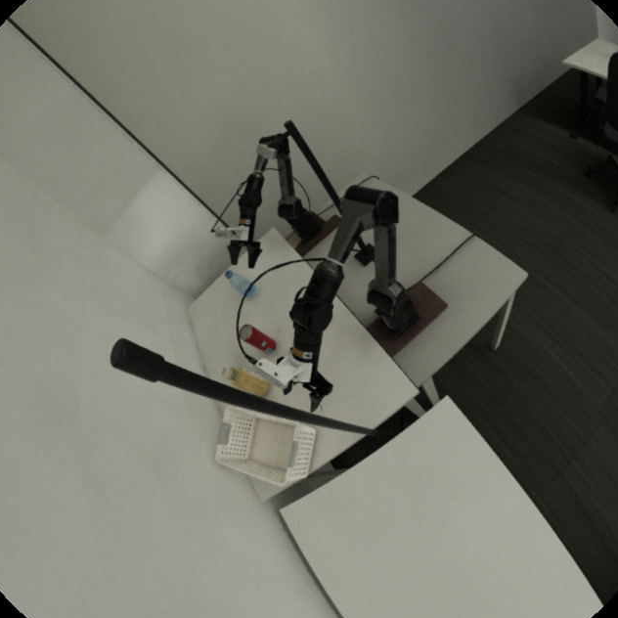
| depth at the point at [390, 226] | 22.8 inches |
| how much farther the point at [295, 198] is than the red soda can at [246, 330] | 5.6 inches |
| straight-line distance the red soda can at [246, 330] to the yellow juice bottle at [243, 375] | 6.0 inches |
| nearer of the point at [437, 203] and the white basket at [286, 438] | The white basket at [286, 438] |
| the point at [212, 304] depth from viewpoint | 51.5 inches |
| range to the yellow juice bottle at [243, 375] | 33.6 inches |
